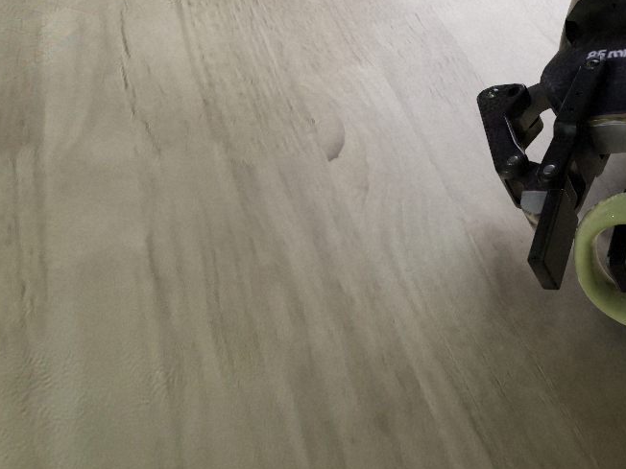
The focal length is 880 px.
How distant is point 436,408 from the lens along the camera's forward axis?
13.93 inches

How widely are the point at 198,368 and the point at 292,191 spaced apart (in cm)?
11.8

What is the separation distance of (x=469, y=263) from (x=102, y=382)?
0.566 ft

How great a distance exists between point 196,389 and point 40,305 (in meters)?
0.096

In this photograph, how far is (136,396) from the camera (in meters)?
0.371

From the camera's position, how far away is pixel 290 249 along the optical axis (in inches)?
16.73

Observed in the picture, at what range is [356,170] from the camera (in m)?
0.463

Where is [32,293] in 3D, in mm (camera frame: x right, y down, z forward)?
(-135, 29, 420)

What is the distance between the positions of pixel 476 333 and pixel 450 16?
25.8 centimetres

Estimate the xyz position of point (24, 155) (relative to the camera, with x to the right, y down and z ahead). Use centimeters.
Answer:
(-16.5, -4.5, 49.9)

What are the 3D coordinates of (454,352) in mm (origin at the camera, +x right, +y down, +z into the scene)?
(59, 49, 373)

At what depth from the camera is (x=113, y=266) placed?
16.86 inches

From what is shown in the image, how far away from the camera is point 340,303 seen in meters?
0.398

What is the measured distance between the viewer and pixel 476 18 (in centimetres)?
55.8

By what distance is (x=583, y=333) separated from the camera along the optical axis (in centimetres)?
37.4

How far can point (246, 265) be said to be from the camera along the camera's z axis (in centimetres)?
42.0

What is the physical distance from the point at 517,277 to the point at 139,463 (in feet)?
0.599
